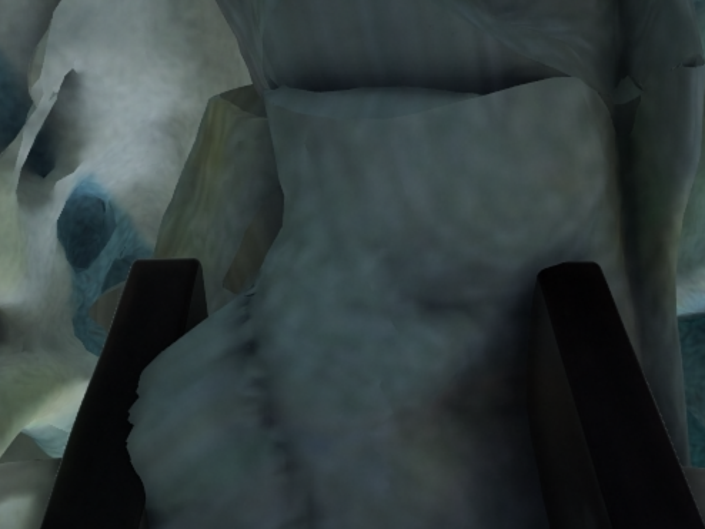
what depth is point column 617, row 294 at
The range from the camera to point column 617, row 294 is 9.4 centimetres.

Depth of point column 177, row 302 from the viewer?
The range from the camera to point column 177, row 302 is 8.1 centimetres.

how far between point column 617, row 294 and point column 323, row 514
The straight-line distance between point column 617, row 294 and point column 323, row 514 is 4.5 centimetres.

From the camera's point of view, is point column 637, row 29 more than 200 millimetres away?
no

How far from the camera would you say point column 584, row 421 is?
Point column 584, row 421 sits 6.9 centimetres from the camera.

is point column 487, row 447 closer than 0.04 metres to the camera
no

